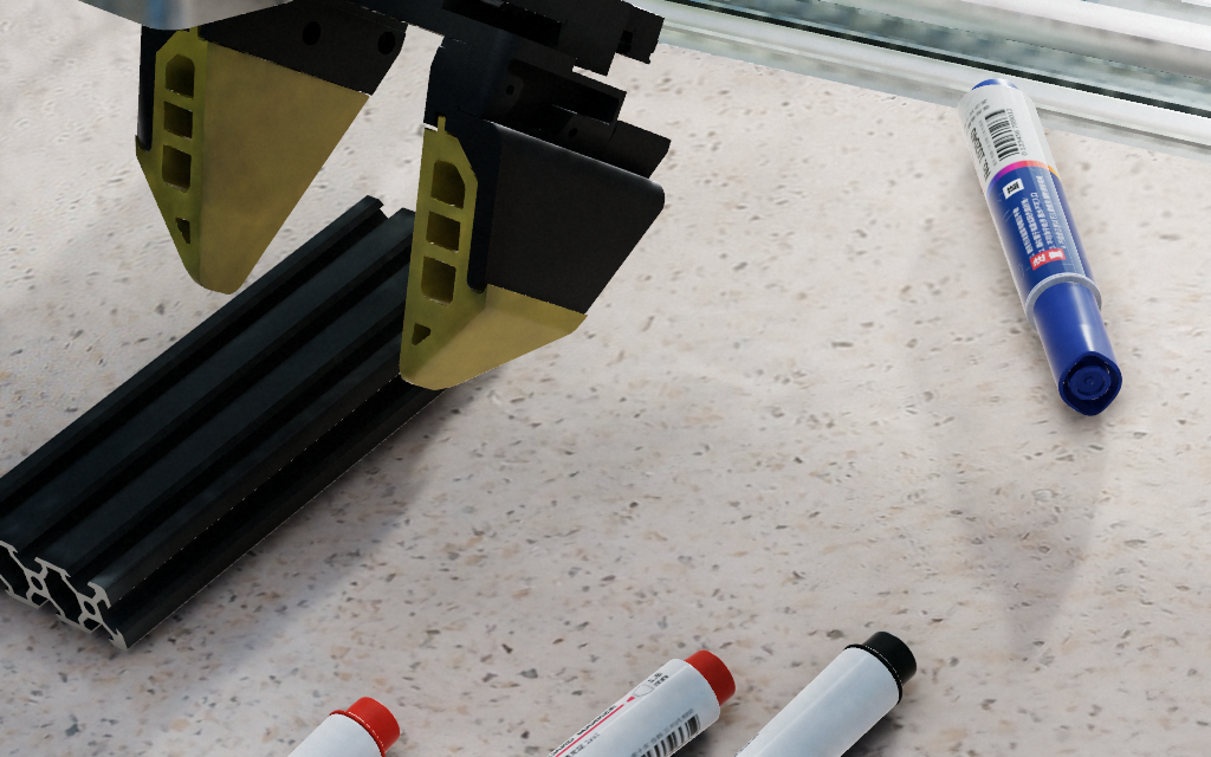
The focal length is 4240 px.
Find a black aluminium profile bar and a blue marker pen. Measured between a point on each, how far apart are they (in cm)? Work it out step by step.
Black aluminium profile bar: at (161, 463), depth ~ 103.3 cm
Blue marker pen: at (1006, 182), depth ~ 104.9 cm
Offset across the image ~ 21.9 cm
Depth offset = 104.9 - 103.3 = 1.6 cm
Total distance = sqrt(offset across the image**2 + depth offset**2) = sqrt(21.9**2 + 1.6**2) = 22.0 cm
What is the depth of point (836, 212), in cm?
109.0
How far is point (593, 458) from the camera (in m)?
1.03
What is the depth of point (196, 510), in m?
1.01
